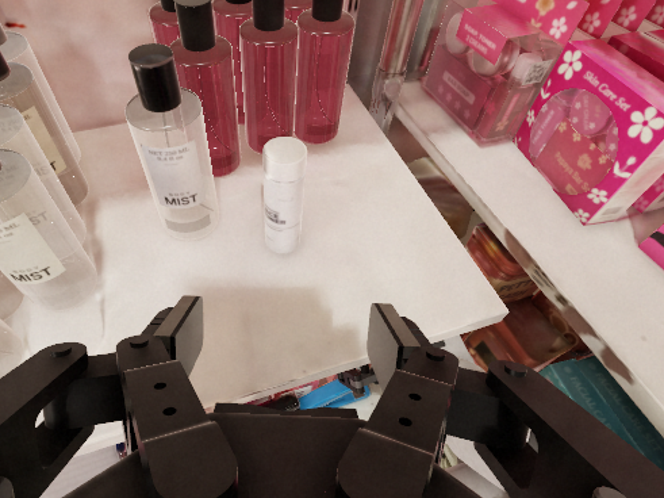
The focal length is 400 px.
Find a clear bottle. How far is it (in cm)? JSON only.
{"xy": [183, 168], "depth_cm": 29.8}
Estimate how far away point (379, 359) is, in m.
0.14
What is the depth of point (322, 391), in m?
0.61
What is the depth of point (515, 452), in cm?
10.1
